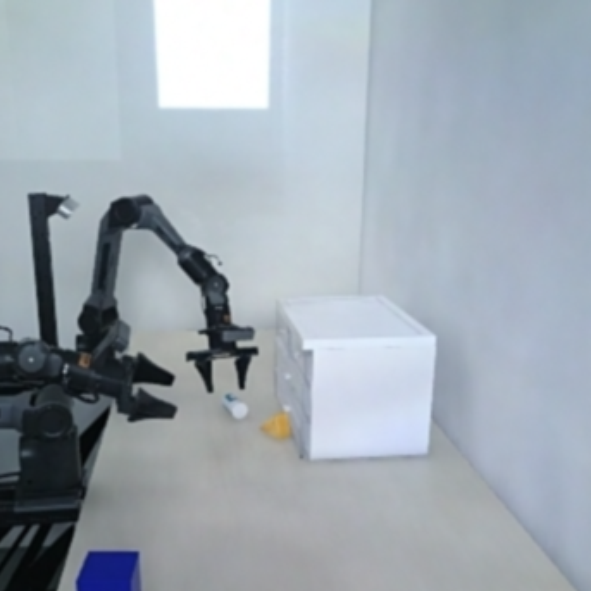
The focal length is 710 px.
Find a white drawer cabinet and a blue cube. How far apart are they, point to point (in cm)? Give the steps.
White drawer cabinet: pixel (343, 369), depth ≈ 129.3 cm
Blue cube: pixel (100, 588), depth ≈ 77.7 cm
Offset across the image ≈ 39.8 cm
Depth offset = 129.3 − 77.7 = 51.6 cm
Total distance = √(offset across the image² + depth offset²) = √(39.8² + 51.6²) = 65.2 cm
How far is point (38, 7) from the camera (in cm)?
192.9
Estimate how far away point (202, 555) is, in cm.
103.4
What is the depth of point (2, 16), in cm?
192.9
